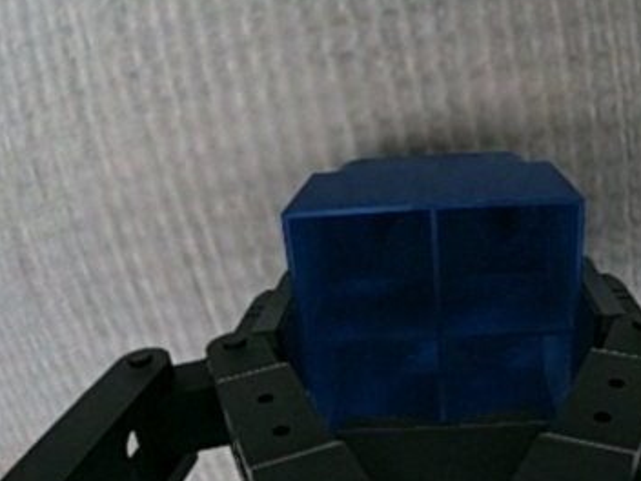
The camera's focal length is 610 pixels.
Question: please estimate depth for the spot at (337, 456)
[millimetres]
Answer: About 69 millimetres from the camera.

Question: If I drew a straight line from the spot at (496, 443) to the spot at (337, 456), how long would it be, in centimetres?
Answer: It comes to 2.5 centimetres.

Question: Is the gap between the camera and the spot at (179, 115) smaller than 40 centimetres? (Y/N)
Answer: Y

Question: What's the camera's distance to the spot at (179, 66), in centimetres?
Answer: Estimated at 19.7 centimetres.

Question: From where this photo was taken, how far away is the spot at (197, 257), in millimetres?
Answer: Its depth is about 219 millimetres.

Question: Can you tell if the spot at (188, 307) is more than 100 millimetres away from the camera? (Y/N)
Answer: Y

